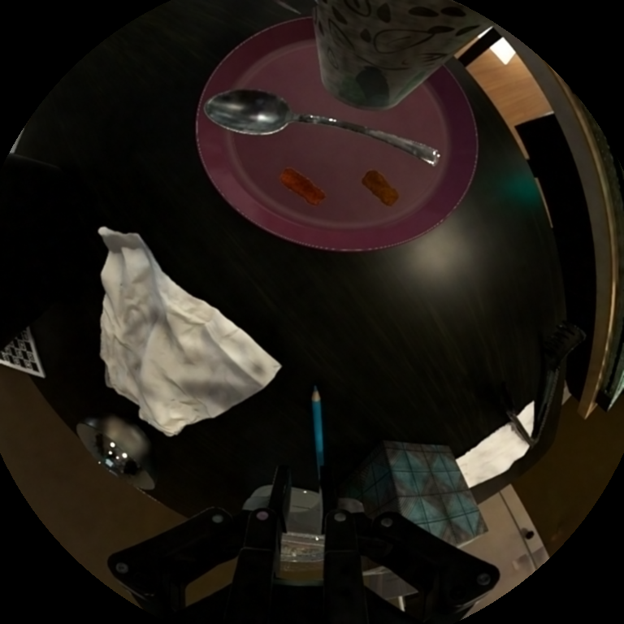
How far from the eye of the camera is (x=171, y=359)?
0.565 feet

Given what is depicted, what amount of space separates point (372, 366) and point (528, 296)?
178 millimetres

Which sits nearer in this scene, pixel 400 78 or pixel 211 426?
pixel 400 78

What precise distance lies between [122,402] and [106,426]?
0.172ft

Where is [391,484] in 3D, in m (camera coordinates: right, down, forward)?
(0.073, 0.159, 0.168)

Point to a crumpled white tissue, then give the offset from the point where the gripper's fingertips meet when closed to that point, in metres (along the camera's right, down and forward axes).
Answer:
[180,367], offset (-0.108, -0.049, 0.061)

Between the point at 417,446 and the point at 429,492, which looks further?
the point at 417,446

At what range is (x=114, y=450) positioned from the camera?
0.690 feet

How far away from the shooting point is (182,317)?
15.0cm

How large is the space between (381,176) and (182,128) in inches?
5.89

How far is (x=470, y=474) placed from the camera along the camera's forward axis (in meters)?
0.267

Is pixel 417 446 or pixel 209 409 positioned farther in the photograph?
pixel 417 446

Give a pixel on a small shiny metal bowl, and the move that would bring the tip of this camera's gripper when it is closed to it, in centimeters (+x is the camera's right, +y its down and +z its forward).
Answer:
(108, 442), offset (-28.4, 8.8, 9.3)

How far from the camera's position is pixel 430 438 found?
0.739ft

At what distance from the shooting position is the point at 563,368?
0.666 feet

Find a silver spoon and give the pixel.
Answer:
(255, 110)

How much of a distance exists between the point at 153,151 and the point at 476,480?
2.067ft

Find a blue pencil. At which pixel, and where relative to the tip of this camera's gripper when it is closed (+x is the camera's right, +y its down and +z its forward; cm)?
(318,428), offset (1.0, 1.2, 8.8)

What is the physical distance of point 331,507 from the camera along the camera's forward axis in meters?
0.079

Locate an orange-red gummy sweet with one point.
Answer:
(301, 188)

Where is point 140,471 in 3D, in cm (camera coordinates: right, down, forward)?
(-23.8, 22.3, 21.3)

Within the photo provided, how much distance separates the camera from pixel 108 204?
0.135 meters
